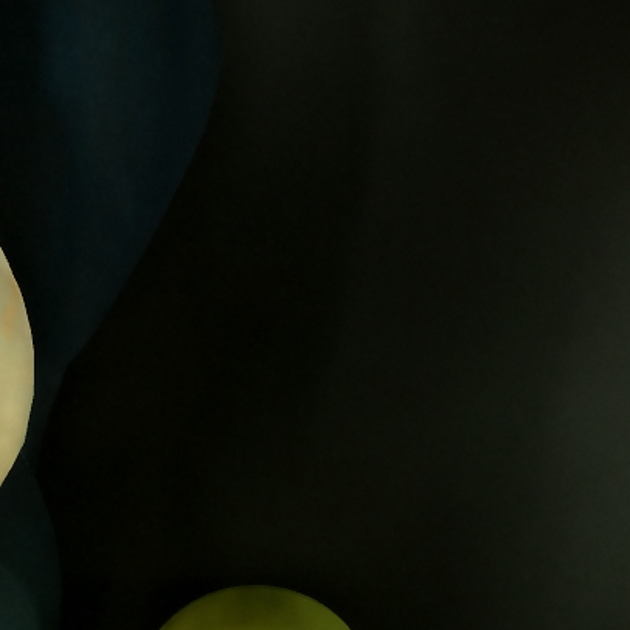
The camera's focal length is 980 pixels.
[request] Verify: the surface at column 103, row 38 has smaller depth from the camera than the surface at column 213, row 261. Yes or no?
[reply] yes
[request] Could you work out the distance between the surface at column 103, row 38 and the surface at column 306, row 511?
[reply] Around 0.114 m, point to point.
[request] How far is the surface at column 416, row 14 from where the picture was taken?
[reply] Roughly 0.211 m from the viewpoint.
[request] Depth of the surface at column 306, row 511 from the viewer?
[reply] About 0.218 m from the camera.
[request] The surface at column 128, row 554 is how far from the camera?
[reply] The surface at column 128, row 554 sits about 0.216 m away.
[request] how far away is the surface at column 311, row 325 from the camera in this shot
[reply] The camera is 0.215 m from the surface at column 311, row 325.
